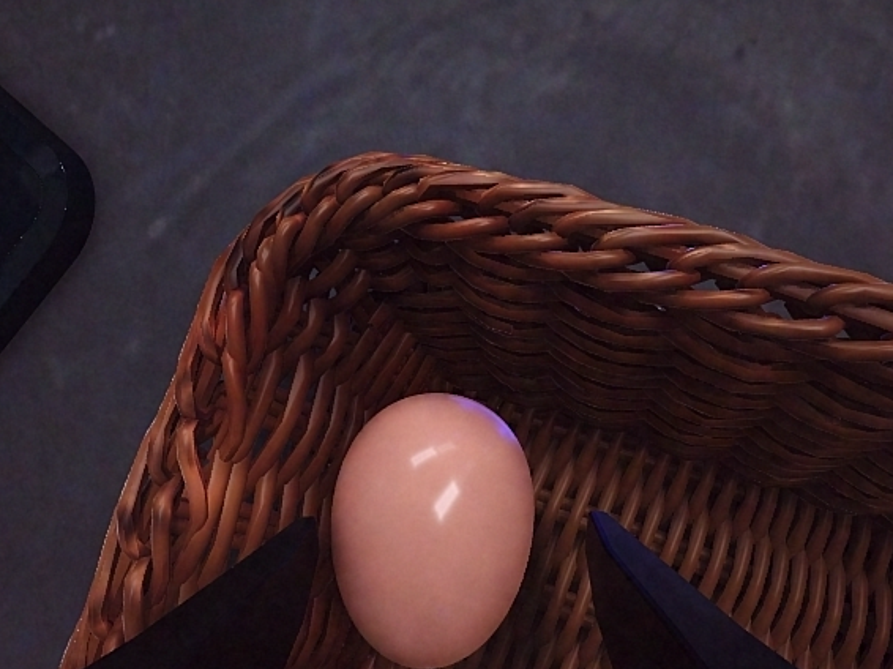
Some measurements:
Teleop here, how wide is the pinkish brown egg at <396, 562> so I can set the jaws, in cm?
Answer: about 4.0 centimetres
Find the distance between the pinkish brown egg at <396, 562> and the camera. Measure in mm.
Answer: about 95 millimetres
